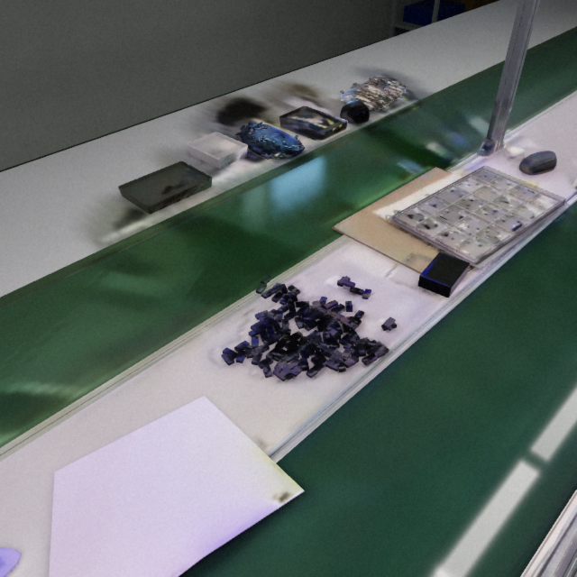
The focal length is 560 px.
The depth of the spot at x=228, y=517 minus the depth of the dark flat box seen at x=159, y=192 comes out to -0.79 m.
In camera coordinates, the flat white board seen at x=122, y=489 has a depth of 0.98 m.
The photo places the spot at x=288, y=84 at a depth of 2.51 m.
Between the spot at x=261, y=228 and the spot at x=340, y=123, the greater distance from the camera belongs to the spot at x=340, y=123.
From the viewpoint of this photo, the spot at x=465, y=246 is 1.51 m away.
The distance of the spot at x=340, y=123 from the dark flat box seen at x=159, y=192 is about 0.78 m.
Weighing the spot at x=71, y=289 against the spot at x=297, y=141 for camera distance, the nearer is the spot at x=71, y=289.
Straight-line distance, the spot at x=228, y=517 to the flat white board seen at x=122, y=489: 0.20 m.
